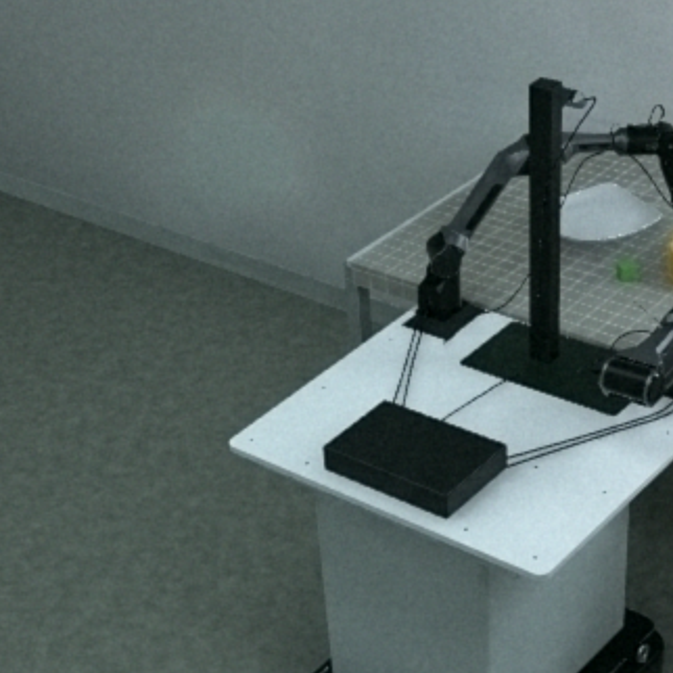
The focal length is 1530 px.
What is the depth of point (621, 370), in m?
2.634
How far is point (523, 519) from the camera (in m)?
2.662
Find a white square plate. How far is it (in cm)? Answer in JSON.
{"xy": [588, 224], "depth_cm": 347.9}
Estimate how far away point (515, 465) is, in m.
2.788
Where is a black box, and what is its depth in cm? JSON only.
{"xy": [448, 471], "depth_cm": 270.8}
